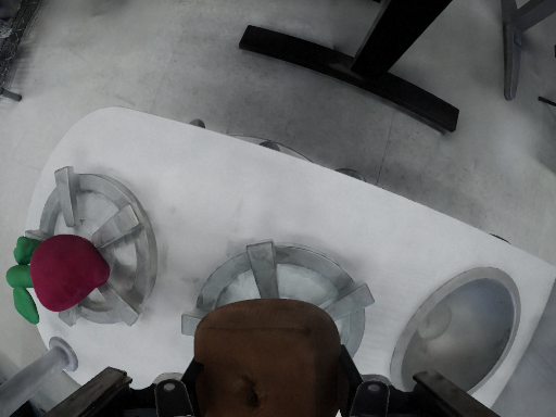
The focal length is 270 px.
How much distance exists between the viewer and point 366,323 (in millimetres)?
201

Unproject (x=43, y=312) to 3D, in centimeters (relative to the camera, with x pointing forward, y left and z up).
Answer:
(20.4, 25.1, -11.1)

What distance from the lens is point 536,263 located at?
0.20m

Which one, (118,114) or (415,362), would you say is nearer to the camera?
(118,114)

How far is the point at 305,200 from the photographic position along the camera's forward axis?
0.643ft

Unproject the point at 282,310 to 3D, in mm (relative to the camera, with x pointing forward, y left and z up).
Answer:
(107, -2, -42)

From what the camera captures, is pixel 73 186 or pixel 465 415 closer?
pixel 465 415

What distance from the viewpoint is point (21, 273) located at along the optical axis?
14.6 centimetres

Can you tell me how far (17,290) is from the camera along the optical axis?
14.3 cm

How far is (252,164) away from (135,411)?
0.17 m

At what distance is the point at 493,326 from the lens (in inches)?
8.88

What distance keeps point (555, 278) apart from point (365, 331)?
0.26 m

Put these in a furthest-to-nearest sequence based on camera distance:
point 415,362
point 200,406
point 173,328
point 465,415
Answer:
point 415,362 > point 173,328 > point 200,406 > point 465,415

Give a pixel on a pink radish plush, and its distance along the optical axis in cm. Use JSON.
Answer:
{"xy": [59, 260], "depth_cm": 14.8}

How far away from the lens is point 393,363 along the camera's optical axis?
199 mm

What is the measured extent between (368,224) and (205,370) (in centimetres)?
14.9

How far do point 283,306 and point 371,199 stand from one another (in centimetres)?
12.0

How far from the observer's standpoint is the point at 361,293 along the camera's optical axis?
0.17 metres
